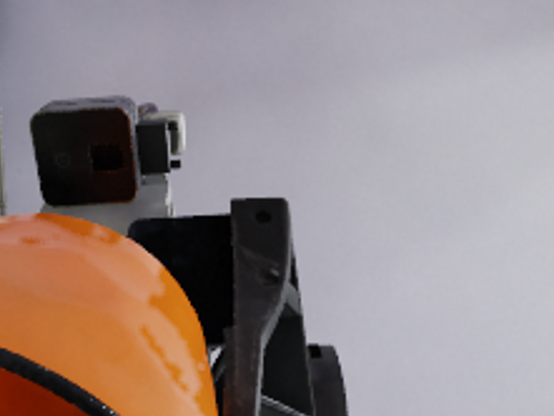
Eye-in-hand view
Depth comparison of the spot at column 63, row 264 and the spot at column 269, row 367: the farther is the spot at column 269, row 367.
Measured point to point, the spot at column 151, row 347 and the spot at column 63, row 264 are 23 millimetres apart.
In the real scene, the spot at column 269, row 367 and the spot at column 277, row 374 are separated by 3 millimetres, point to point.
Relative to the camera, the spot at column 121, row 166 sits at a depth of 253 millimetres.
Comparing the spot at column 151, row 347 with the spot at column 56, row 239, the nearer to the camera is the spot at column 151, row 347.
The spot at column 251, row 367 lies at a distance from the spot at column 56, row 239 of about 53 millimetres.
In camera coordinates, the spot at column 251, row 367 has a depth of 136 millimetres.
